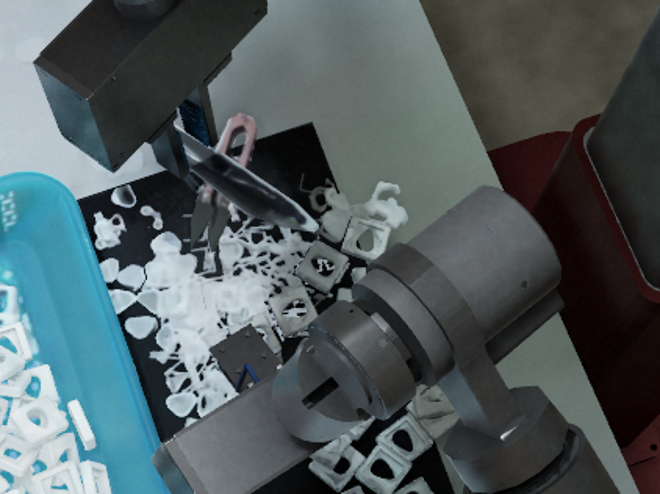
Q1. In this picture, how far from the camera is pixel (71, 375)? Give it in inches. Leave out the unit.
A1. 47.6

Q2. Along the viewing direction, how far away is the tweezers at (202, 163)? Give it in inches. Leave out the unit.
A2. 45.4

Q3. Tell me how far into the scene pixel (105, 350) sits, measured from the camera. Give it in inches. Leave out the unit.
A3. 46.0

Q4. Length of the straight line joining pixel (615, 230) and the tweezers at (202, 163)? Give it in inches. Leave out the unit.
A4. 10.8

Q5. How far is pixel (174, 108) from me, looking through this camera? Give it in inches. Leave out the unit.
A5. 42.0

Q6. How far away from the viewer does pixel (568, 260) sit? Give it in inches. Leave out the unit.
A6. 50.3

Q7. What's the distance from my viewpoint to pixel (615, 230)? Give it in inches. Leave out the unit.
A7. 46.3

